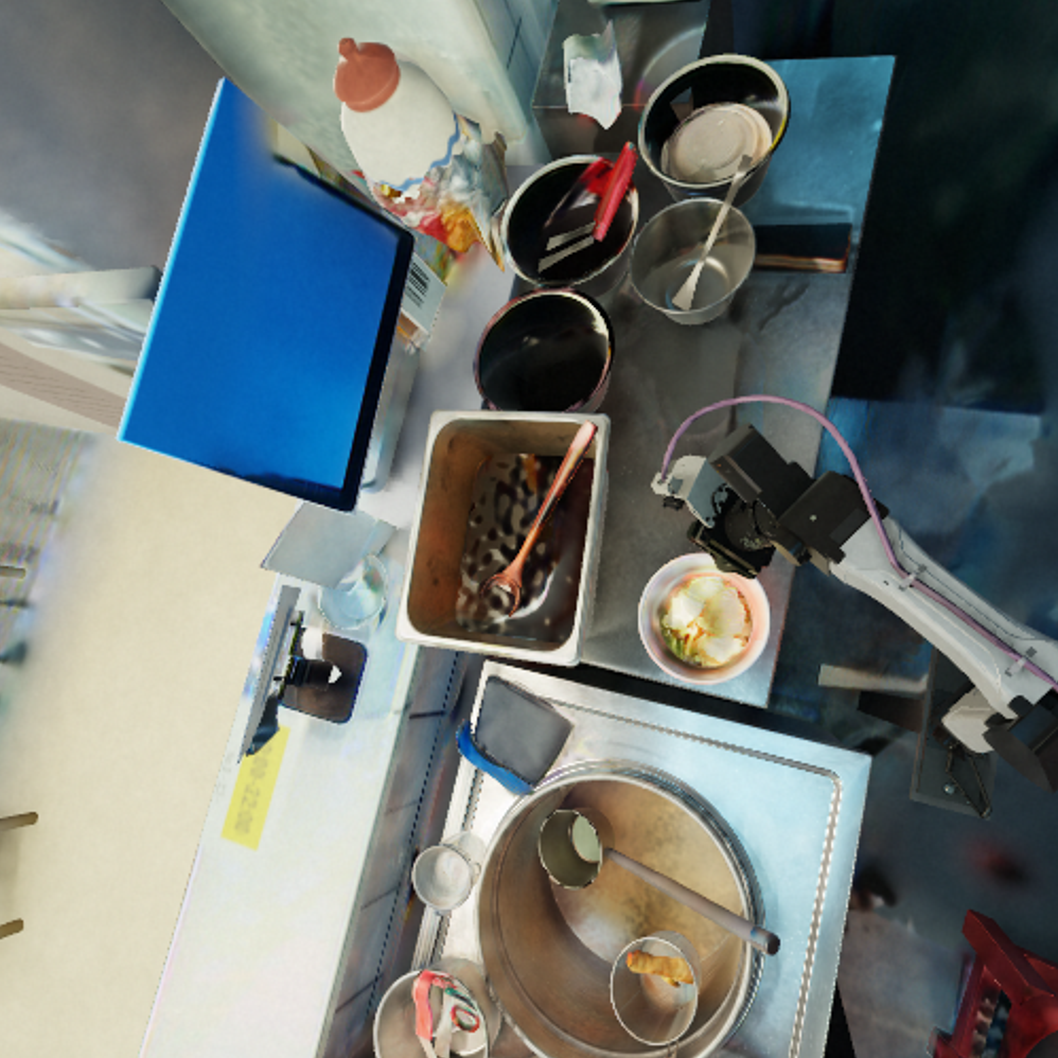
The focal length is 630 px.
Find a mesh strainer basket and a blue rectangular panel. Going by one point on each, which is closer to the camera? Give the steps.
Mesh strainer basket: pixel (647, 1020), depth: about 97.0 cm
Blue rectangular panel: pixel (308, 321), depth: about 71.3 cm
Compare the depths: 71.3 < 97.0
Answer: blue rectangular panel
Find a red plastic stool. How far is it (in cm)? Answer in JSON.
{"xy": [1023, 976], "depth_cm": 122.4}
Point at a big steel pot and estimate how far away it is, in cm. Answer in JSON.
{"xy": [577, 1025], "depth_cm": 97.9}
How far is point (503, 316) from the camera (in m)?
0.924
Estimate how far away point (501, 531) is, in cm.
94.8
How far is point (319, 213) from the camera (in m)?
0.717
